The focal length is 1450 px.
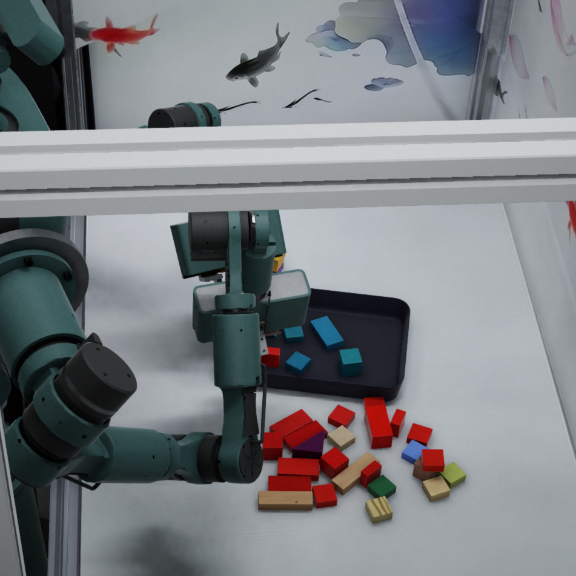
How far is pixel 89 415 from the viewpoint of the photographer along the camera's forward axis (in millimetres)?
1514

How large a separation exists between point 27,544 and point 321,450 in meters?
0.501

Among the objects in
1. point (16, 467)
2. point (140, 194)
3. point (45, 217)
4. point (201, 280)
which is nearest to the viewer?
point (140, 194)

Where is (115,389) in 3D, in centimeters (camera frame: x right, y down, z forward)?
(-17.9, 10.5, 150.0)

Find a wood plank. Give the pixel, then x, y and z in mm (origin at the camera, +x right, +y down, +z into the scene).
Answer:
(304,497), at (23, 290, 2005)

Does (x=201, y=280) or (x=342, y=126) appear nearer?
(x=342, y=126)

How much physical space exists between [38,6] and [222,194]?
0.791 m

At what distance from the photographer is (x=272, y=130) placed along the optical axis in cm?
94.1

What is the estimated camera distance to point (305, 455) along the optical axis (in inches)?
80.90

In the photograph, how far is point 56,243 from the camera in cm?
164.2

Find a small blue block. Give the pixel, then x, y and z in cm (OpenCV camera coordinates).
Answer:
[298, 363], at (1.6, 11.3, 218.2)

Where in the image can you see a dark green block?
(384, 484)

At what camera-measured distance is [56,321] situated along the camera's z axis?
157.8 cm

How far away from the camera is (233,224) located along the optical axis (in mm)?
1785

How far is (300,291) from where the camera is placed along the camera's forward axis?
1936 millimetres

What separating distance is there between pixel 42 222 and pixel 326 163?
31.31 inches

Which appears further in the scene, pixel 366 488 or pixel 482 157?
pixel 366 488

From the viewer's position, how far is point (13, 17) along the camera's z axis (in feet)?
5.337

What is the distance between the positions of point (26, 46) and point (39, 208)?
28.19 inches

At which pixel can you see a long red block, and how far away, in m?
(380, 433), 2.074 m

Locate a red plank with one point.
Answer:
(302, 465)

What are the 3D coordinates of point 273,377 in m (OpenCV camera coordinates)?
(-0.021, 0.132, 2.140)
